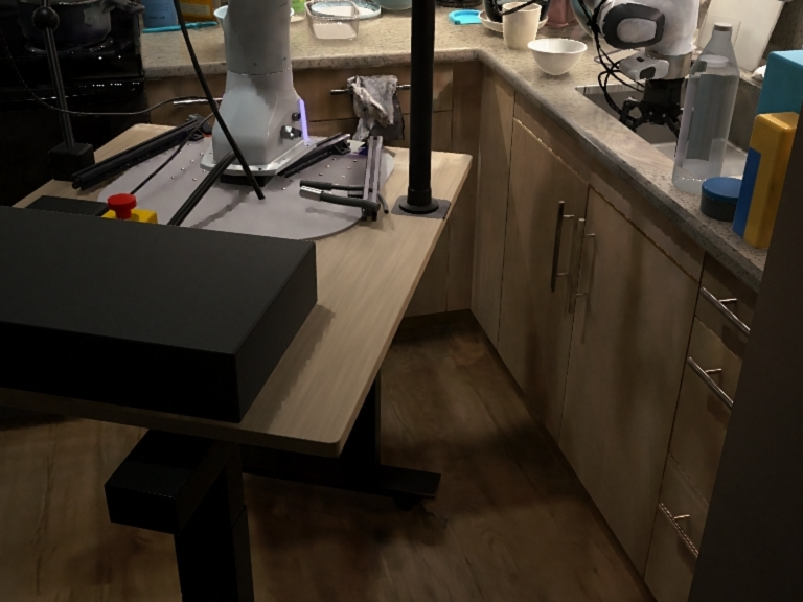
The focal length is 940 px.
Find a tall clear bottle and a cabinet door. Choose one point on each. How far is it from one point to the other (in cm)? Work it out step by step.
Tall clear bottle: at (704, 163), depth ≈ 146.2 cm
Cabinet door: at (536, 181), depth ≈ 205.9 cm
Difference across the image ≈ 18.2 cm
Depth difference = 205.9 - 146.2 = 59.7 cm
Total distance = sqrt(difference across the image^2 + depth difference^2) = sqrt(18.2^2 + 59.7^2) = 62.4 cm
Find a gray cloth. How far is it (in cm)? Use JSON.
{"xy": [371, 109], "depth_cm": 219.3}
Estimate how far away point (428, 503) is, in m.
2.10
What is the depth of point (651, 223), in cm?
158.3
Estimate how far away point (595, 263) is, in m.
1.82
